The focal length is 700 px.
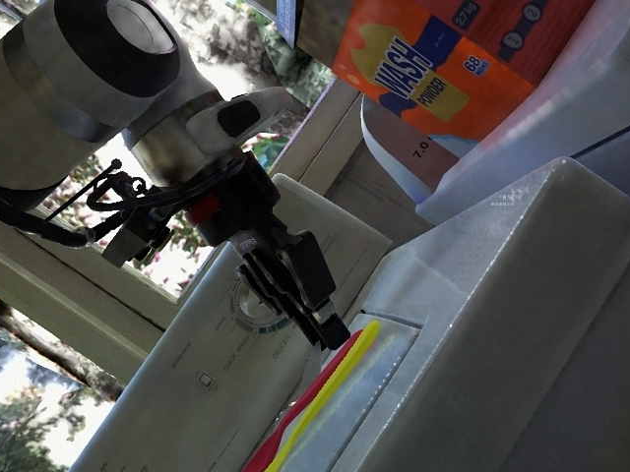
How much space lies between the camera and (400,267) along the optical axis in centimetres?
66.0

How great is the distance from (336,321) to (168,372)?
356mm

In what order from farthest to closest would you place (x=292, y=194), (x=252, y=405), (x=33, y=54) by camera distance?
(x=292, y=194)
(x=252, y=405)
(x=33, y=54)

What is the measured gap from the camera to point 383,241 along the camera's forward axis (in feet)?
2.724

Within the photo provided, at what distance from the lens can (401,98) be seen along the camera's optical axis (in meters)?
0.718

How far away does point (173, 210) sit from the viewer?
550 millimetres

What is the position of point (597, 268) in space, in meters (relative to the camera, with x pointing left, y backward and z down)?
(-0.110, -0.272, 0.013)

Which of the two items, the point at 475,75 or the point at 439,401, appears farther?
the point at 475,75

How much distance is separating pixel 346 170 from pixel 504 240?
86.1 centimetres

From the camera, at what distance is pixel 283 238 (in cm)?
54.3

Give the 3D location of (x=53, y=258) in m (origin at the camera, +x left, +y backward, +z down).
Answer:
(0.422, -1.150, 0.036)

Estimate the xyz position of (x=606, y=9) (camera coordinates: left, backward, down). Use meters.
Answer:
(-0.192, -0.458, -0.150)

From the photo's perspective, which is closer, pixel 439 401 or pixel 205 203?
pixel 439 401

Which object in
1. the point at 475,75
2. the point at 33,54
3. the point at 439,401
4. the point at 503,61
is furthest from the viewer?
the point at 475,75

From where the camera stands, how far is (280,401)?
2.664ft

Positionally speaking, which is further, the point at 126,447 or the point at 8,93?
the point at 126,447

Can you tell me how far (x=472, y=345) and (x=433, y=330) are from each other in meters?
0.052

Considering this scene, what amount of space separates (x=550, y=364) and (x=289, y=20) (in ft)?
1.736

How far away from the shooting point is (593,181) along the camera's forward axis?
0.279 metres

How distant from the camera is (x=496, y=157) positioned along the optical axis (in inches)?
21.43

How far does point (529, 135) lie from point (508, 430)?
0.252 metres

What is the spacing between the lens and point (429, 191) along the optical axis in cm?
82.8

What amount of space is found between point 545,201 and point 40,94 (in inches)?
12.76
